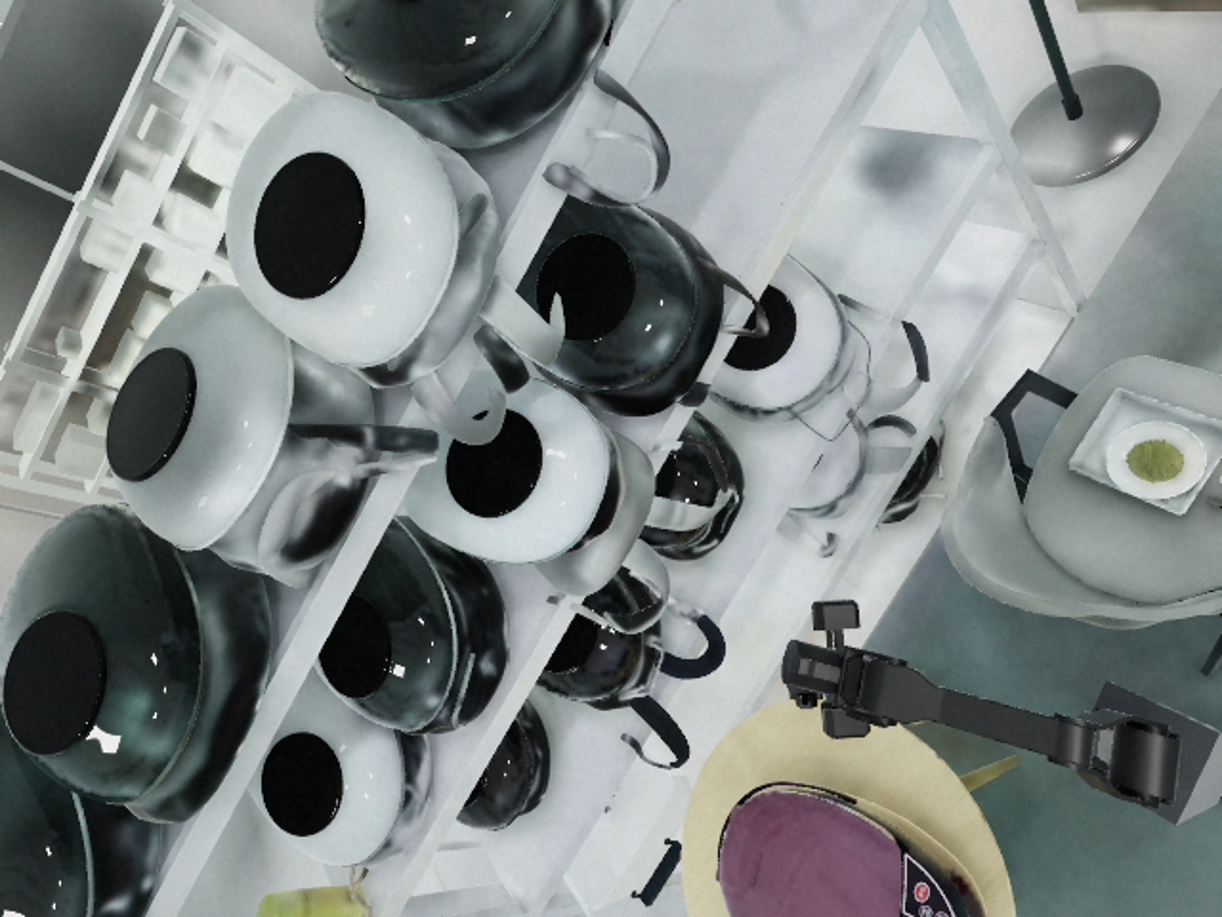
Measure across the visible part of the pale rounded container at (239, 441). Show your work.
Real size ≈ 35.6 cm
Edges: (133, 363), (350, 523)
Size in the image = √((350 - 133)² + (523 - 363)²) = 270 px
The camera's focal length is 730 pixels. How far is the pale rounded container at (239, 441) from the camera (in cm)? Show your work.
Distance = focal length × real size / size in the image = 730 × 35.6 / 270 = 96.3 cm
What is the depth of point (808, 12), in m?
1.300
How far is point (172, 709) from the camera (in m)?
0.907
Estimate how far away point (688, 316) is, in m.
1.160
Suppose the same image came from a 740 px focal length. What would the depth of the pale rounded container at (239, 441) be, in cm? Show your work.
Distance = focal length × real size / size in the image = 740 × 35.6 / 270 = 97.6 cm
